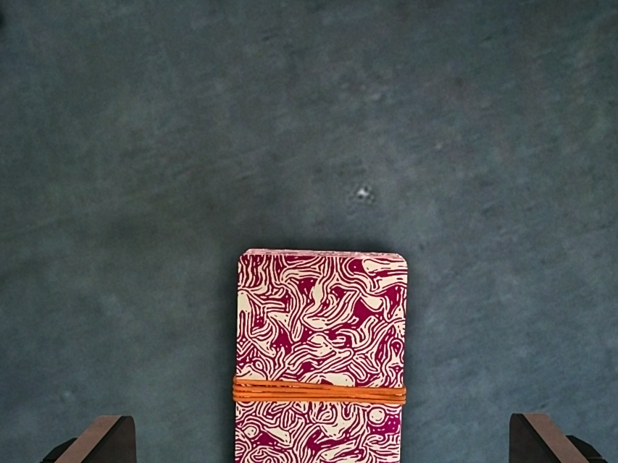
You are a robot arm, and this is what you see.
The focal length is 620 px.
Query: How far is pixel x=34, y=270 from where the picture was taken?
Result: 23.3 centimetres
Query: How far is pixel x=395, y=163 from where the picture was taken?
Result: 22.5 centimetres
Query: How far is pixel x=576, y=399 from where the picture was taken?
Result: 23.1 centimetres
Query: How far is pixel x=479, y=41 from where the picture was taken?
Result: 22.1 centimetres
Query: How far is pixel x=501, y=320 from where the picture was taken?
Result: 22.9 centimetres
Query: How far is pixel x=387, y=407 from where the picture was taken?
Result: 21.9 centimetres
